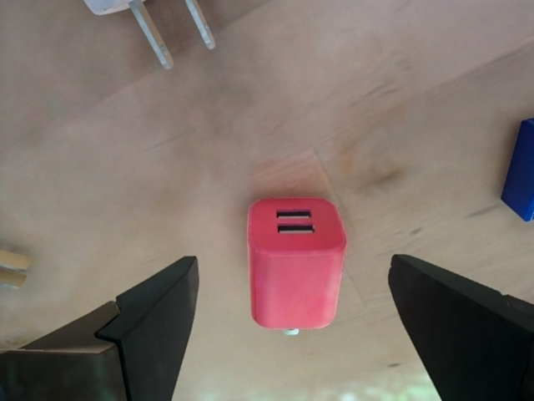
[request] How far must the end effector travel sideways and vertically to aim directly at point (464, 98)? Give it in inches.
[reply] Right: 2.2 in / up: 2.1 in.
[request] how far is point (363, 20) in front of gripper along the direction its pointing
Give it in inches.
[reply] 0.5 in.
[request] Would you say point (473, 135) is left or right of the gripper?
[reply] Right.
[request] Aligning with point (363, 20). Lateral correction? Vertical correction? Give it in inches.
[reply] Right: 0.8 in / up: 3.0 in.
